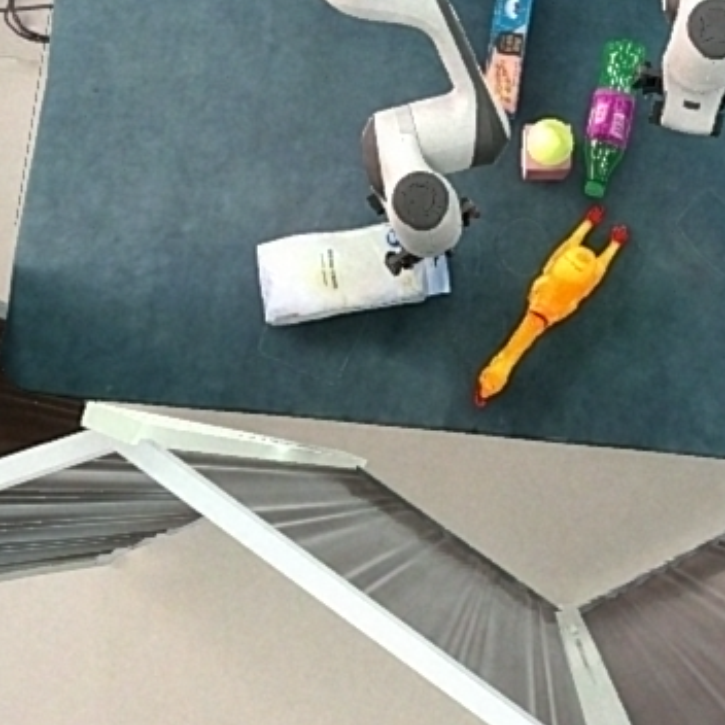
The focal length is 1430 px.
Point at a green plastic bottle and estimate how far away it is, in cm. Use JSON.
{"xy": [616, 114], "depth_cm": 215.3}
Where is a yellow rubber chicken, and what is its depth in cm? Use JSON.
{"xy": [563, 268], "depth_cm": 210.4}
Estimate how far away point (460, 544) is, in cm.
268.6
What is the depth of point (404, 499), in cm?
270.0
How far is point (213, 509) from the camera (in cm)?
118.6
